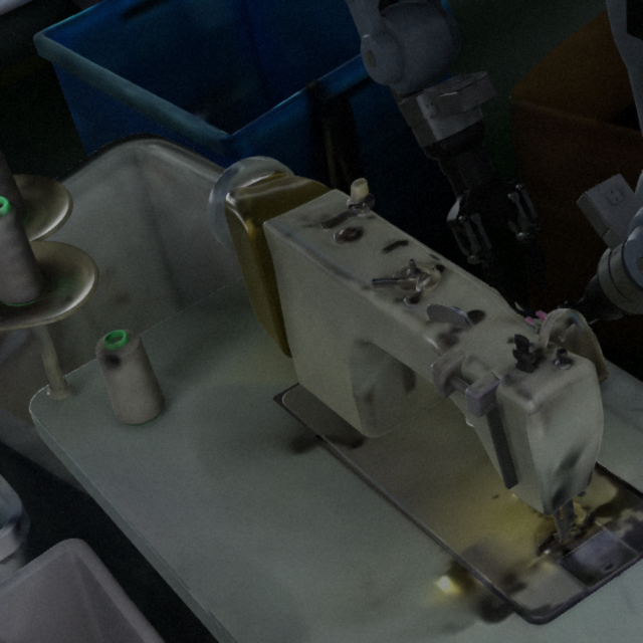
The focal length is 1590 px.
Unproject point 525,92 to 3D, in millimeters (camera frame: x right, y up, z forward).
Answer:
(352, 393, 2738)

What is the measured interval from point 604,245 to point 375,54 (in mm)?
1224

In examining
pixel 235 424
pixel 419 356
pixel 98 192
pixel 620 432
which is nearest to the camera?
pixel 419 356

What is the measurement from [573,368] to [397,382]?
1.099 ft

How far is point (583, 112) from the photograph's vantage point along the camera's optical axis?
2.790 metres

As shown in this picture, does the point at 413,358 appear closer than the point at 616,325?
Yes

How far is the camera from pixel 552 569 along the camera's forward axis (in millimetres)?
1513

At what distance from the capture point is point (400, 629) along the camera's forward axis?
1.494m

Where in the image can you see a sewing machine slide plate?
(586, 557)

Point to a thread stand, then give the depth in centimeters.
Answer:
(47, 215), 165.8 centimeters

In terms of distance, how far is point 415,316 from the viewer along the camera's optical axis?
1513 millimetres

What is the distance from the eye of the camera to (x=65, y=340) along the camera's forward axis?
273.0 centimetres

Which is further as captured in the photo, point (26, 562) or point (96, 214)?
point (96, 214)

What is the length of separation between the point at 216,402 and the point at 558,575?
50.2 cm

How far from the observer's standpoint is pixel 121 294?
9.161ft

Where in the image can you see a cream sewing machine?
(415, 376)

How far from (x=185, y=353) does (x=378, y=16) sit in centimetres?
50.6

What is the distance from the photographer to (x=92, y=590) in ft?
5.870

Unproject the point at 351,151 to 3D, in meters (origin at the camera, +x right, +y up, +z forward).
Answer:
(0.056, 0.321, 3.005)

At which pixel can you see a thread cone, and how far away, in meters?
(144,400), 1.816 meters

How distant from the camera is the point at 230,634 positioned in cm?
153.7
